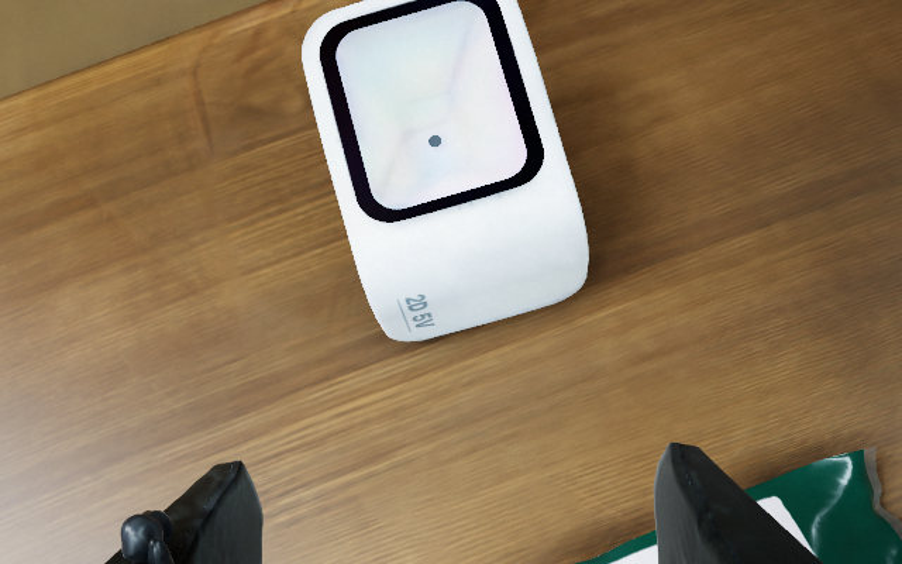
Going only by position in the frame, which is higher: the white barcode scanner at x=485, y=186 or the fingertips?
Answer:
the white barcode scanner at x=485, y=186
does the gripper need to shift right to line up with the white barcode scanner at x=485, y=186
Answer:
yep
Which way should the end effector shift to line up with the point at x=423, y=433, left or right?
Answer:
left
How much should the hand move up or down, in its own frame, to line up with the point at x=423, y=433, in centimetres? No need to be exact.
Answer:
down: 14
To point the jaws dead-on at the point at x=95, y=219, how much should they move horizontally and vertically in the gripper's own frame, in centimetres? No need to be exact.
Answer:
left: 18, down: 9
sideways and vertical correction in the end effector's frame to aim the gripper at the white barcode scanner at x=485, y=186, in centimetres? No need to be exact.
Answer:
right: 1, down: 4
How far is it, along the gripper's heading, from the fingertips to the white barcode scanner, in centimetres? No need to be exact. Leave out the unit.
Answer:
19
